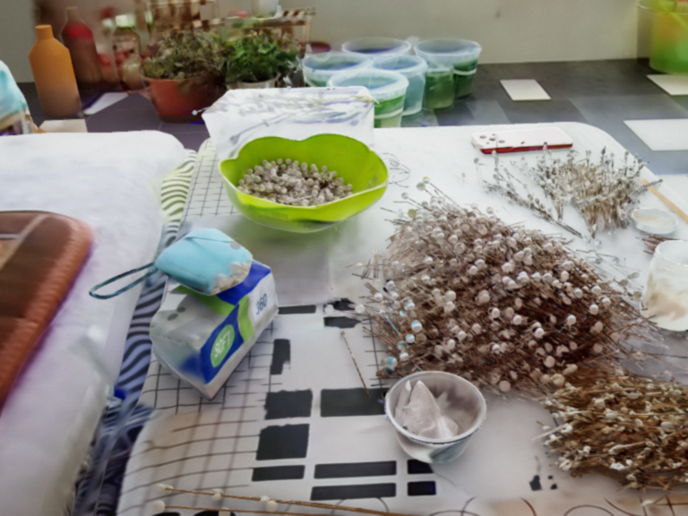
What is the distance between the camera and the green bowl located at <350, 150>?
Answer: 99.5 centimetres
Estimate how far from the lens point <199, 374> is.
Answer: 61.1 centimetres
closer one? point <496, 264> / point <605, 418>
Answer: Point <605, 418>
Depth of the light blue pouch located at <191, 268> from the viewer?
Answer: 63.2 centimetres
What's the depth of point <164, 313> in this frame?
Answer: 62.3 centimetres
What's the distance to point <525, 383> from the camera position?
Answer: 63.2 centimetres
